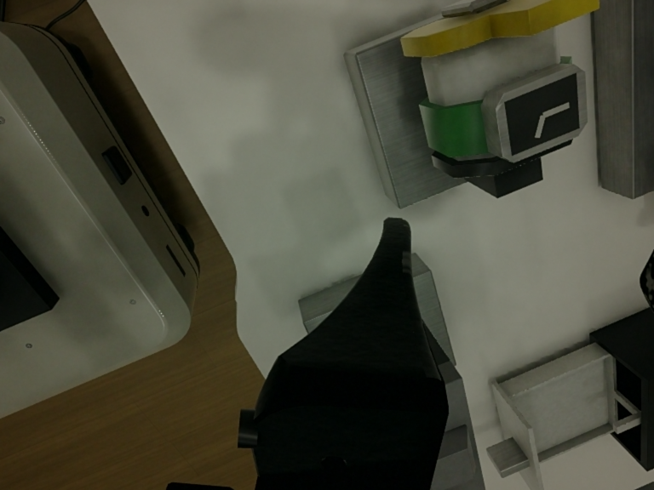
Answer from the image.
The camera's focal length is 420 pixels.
* **distance from camera to the black box at (599, 373):** 342 millimetres
* **measured depth of the yellow plate at (506, 25):** 130 millimetres
* **the surface at (604, 48) camera range:** 233 millimetres
* **estimated depth of the watch at (536, 98):** 144 millimetres
* **the watch at (536, 98) distance from the black box at (599, 373):** 294 millimetres
* **camera distance difference the surface at (99, 395) vs the surface at (645, 162):** 896 millimetres
* **the surface at (275, 46) range from camera:** 209 millimetres
* **distance from camera to the surface at (176, 35):** 199 millimetres
